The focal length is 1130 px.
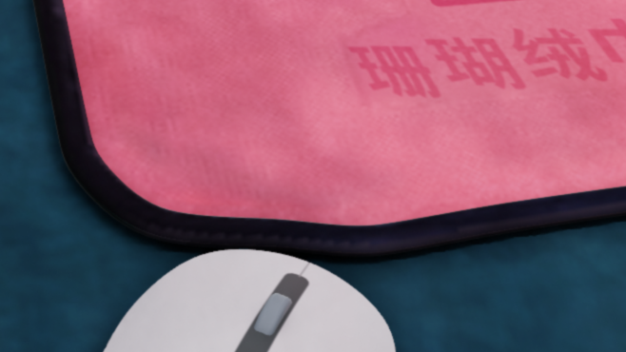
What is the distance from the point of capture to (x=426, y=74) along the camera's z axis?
12.67 inches

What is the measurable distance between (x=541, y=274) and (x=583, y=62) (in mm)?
76

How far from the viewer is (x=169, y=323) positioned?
239 mm

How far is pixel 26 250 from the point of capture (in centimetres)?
27.6

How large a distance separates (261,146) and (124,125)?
36 mm

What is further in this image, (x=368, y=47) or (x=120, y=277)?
(x=368, y=47)

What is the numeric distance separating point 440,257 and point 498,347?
29 mm

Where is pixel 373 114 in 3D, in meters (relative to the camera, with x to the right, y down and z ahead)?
(0.017, -0.017, 0.310)

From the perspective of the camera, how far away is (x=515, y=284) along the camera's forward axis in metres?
0.288

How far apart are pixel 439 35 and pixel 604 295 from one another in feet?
0.305

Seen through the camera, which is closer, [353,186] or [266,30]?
[353,186]

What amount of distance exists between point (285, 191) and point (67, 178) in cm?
5.6

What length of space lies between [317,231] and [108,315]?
5.4 centimetres

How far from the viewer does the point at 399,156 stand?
30.1 cm

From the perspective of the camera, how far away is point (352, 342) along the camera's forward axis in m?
0.248

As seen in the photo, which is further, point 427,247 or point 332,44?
point 332,44

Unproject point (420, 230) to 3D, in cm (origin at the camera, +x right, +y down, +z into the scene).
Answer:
(2.7, 1.4, 28.6)

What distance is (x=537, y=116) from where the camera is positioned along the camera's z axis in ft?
1.040

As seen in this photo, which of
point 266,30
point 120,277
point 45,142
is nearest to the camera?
point 120,277

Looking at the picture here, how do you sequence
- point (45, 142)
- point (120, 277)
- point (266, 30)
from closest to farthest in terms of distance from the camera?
point (120, 277) → point (45, 142) → point (266, 30)

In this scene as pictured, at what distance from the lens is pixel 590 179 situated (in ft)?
1.001

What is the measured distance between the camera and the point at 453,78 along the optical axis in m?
0.322

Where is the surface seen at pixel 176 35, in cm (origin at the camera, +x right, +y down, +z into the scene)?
(-3.8, -3.9, 31.9)
